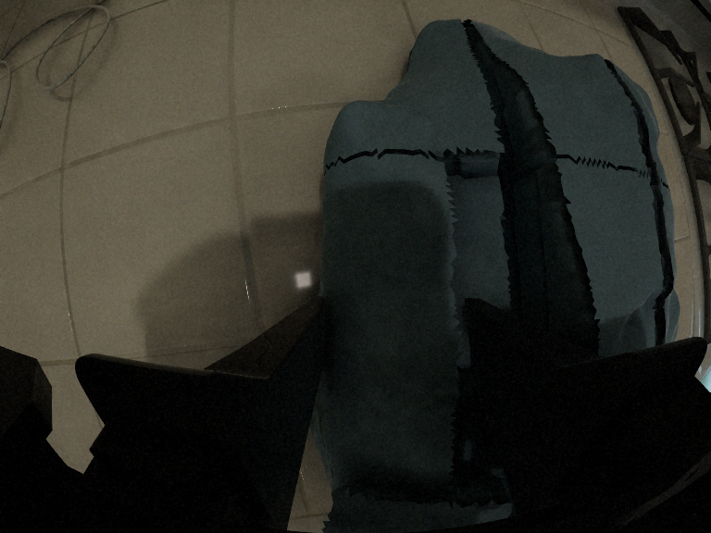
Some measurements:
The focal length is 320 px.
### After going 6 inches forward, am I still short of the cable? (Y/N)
N

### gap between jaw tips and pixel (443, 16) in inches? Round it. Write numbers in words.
eight inches

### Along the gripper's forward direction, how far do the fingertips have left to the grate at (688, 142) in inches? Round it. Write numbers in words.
seven inches

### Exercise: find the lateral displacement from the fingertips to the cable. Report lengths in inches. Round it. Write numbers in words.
left seven inches

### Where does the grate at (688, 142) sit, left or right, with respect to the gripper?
right

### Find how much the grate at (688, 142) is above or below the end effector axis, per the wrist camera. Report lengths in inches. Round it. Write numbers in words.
up four inches

